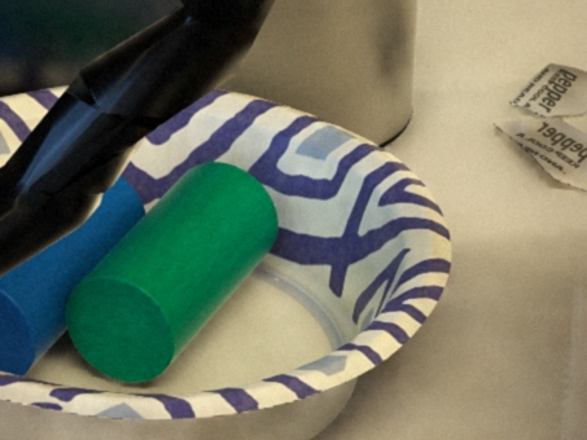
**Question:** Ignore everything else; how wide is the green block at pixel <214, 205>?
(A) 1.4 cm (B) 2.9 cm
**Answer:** B

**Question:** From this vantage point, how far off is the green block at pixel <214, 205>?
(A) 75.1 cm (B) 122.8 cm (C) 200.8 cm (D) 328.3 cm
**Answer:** A

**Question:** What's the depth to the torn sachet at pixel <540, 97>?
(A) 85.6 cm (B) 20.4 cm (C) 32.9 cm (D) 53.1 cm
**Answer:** A

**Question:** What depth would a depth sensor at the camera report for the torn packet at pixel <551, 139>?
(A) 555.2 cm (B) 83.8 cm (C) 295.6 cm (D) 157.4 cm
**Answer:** B

